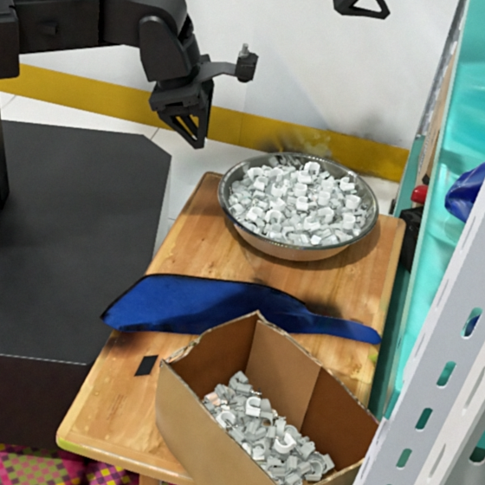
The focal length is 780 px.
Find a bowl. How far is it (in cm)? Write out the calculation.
Location: (264, 245)
Endpoints: (217, 190), (375, 222)
Apparent size = sqrt((375 - 217)^2 + (222 - 190)^2) = 161 px
True size ≈ 24.2 cm
Depth = focal length * true size / apparent size = 780 * 24.2 / 161 = 117.2 cm
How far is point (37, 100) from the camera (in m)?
2.054
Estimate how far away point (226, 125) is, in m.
1.929
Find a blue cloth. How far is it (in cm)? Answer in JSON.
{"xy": [191, 300], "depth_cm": 109.3}
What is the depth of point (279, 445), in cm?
89.0
